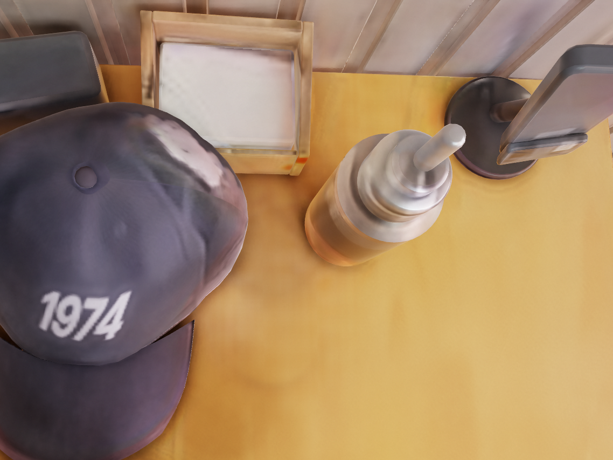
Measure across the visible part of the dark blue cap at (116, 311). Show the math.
True size ≈ 23.5 cm
Edges: (71, 108), (146, 445)
Apparent size = √((146 − 71)² + (445 − 108)²) = 345 px
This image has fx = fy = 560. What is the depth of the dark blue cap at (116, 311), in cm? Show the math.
Distance = focal length × true size ÷ apparent size = 560 × 23.5 ÷ 345 = 38.1 cm
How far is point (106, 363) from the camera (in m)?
0.385
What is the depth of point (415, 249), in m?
0.469
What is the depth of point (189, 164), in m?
0.360
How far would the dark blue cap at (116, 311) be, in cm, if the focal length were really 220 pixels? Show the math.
Distance = focal length × true size ÷ apparent size = 220 × 23.5 ÷ 345 = 15.0 cm
